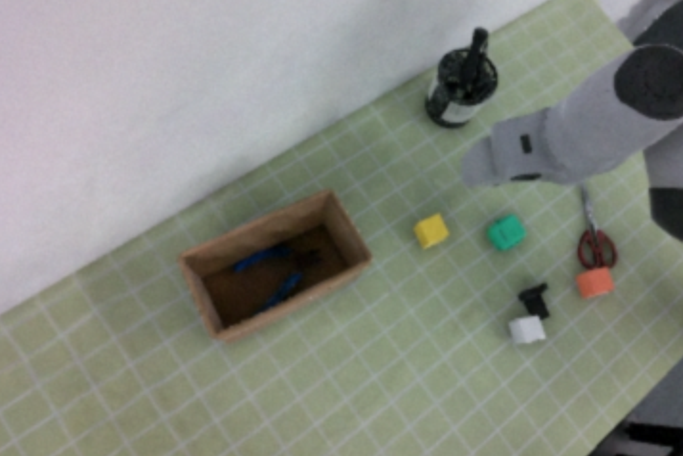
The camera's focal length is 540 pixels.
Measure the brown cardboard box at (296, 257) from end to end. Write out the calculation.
Actual size: about 19.5 cm
Opposite edges: (195, 302), (357, 231)
Size in the image = sqrt((357 - 195)^2 + (302 - 231)^2) = 177 px
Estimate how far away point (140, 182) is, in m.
0.594
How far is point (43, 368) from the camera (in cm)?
64.4
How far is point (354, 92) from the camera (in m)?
0.768
